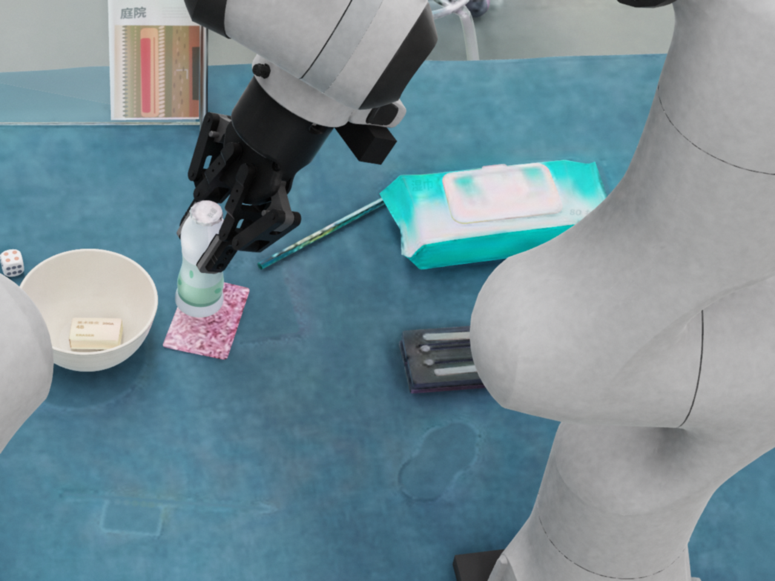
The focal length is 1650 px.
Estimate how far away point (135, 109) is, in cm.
157.9
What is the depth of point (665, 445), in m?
1.066
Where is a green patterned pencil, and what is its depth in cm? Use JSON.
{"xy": [320, 234], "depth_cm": 151.5}
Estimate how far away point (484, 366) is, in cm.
99.8
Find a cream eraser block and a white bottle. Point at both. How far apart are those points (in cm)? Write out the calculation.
Cream eraser block: pixel (95, 337), depth ≈ 139.3 cm
White bottle: pixel (209, 298), depth ≈ 140.0 cm
Difference across the image ≈ 10.1 cm
Depth difference = 140.0 - 139.3 = 0.7 cm
Total distance = √(difference across the image² + depth difference²) = √(10.1² + 0.7²) = 10.1 cm
